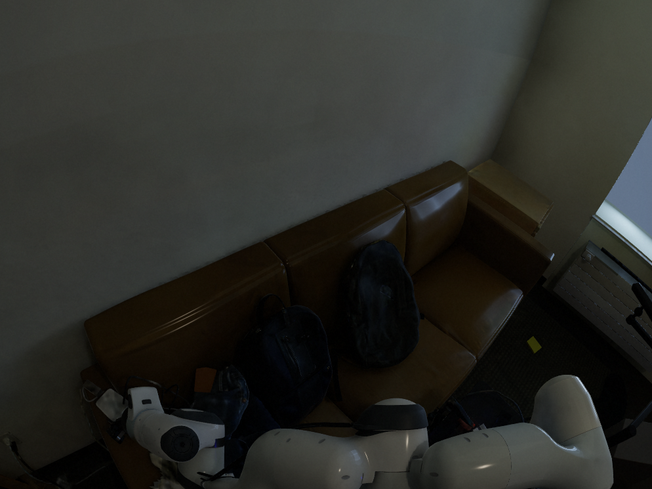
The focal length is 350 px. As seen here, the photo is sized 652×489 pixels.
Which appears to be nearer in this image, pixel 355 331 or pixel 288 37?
pixel 288 37

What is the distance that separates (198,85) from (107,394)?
776 millimetres

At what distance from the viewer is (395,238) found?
4.370ft

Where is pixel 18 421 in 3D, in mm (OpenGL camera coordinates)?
(-988, -583, -712)

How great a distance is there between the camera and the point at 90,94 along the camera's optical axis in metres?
0.465

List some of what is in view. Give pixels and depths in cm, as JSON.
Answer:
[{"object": "dark blue bag", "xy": [294, 353], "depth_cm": 95.8}, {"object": "dark gray bag", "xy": [385, 323], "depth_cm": 127.6}]

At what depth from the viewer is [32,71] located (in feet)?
1.192

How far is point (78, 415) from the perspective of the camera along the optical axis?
91.6 centimetres

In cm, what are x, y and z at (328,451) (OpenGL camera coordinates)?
(0.2, -28.4, -42.0)

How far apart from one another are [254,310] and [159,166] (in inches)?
18.63

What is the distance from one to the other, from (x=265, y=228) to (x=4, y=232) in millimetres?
730

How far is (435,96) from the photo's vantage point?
1248 millimetres

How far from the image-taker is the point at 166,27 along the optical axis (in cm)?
48.4

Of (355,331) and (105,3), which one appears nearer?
(105,3)

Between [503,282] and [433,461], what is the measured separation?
1531 millimetres

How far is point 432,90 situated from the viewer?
1207mm

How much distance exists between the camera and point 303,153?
3.138 feet

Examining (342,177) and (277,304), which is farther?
(342,177)
